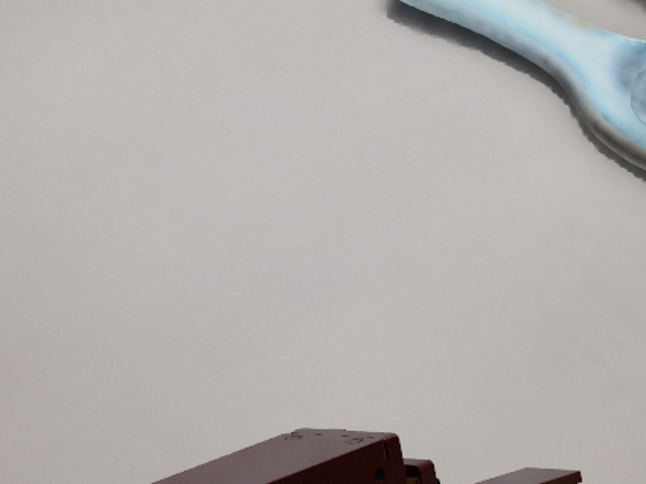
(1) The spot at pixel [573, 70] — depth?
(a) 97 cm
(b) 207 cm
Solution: b
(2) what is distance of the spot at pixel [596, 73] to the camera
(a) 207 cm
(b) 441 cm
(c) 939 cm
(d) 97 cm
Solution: a
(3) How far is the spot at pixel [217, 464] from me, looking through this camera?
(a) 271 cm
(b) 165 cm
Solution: b
